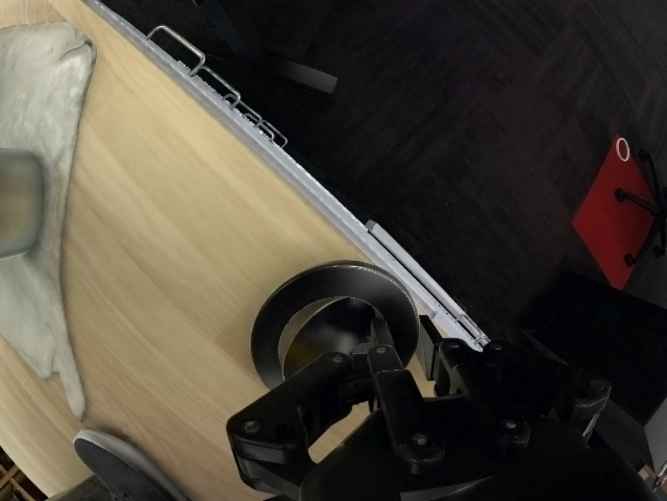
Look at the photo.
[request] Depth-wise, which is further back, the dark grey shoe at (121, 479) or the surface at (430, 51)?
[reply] The surface at (430, 51)
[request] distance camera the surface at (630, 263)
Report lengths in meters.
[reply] 1.008m
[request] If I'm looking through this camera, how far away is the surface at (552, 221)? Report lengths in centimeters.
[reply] 102.3cm
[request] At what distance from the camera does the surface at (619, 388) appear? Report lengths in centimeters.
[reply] 50.4cm
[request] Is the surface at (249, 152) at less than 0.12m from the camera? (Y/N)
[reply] N
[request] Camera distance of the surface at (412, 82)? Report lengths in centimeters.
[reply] 94.2cm
